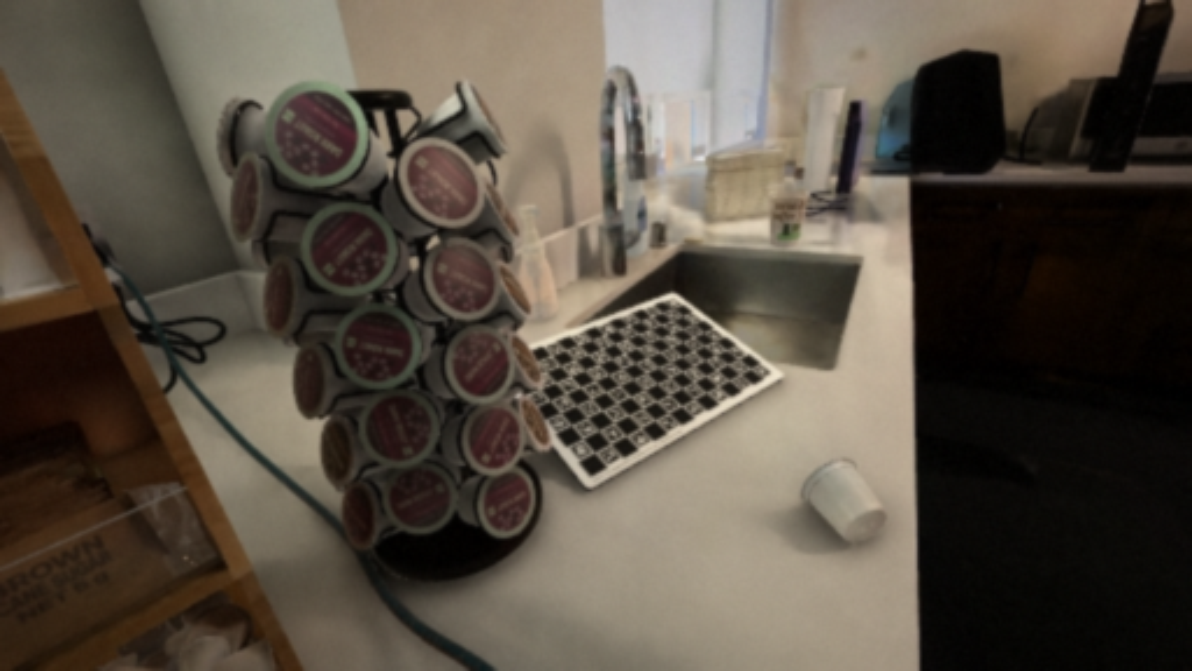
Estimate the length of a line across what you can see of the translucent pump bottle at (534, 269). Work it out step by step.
Real size ≈ 18.5 cm
Opposite edges: (523, 206), (544, 321)
Size in the image = √((544 - 523)² + (321 - 206)²) = 117 px
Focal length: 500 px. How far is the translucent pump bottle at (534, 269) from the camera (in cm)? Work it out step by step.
Distance = focal length × real size / size in the image = 500 × 18.5 / 117 = 79.1 cm
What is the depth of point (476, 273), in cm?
30.4
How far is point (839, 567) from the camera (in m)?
0.366
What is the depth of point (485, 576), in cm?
38.1
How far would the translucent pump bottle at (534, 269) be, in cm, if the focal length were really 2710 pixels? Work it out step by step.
Distance = focal length × real size / size in the image = 2710 × 18.5 / 117 = 428.5 cm
